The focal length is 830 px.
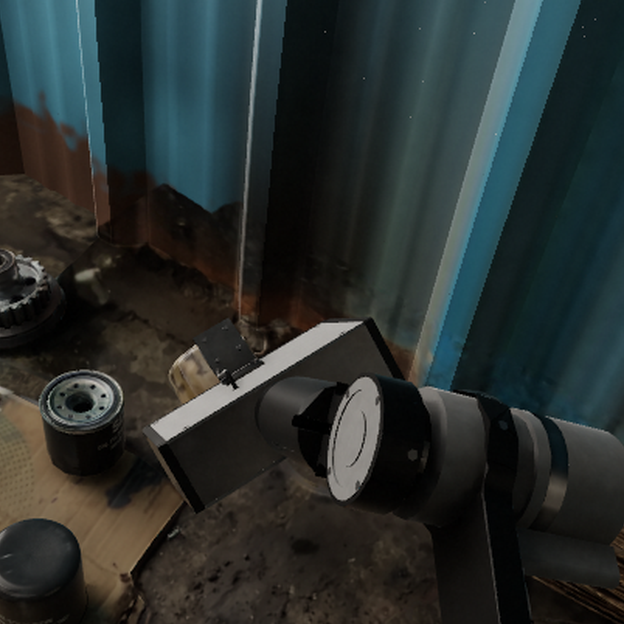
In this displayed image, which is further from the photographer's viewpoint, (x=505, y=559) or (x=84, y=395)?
(x=84, y=395)

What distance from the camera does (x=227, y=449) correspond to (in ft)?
1.467

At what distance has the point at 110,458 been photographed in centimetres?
67.7

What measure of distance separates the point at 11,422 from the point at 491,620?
1.761 ft

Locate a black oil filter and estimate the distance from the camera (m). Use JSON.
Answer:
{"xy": [31, 598], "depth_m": 0.524}

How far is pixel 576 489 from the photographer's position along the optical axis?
1.091ft

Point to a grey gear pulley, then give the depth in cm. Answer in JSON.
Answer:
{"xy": [5, 322], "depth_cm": 77.0}

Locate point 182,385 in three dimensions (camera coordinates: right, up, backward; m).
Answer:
(-0.094, -0.054, -0.594)

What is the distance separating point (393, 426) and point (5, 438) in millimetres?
493

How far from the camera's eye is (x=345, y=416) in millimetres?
349

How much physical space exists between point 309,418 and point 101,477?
14.18 inches

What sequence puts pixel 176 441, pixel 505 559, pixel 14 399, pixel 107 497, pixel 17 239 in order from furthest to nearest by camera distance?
pixel 17 239
pixel 14 399
pixel 107 497
pixel 176 441
pixel 505 559

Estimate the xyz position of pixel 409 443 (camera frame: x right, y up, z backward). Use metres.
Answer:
(0.036, -0.050, -0.311)

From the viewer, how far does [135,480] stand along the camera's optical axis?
68.4cm

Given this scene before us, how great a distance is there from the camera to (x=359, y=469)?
32.0cm

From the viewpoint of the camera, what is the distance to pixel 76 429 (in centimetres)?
63.8

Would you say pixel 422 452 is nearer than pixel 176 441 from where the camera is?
Yes

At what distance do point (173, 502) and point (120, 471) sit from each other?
5.6 cm

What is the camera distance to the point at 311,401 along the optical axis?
1.203 ft
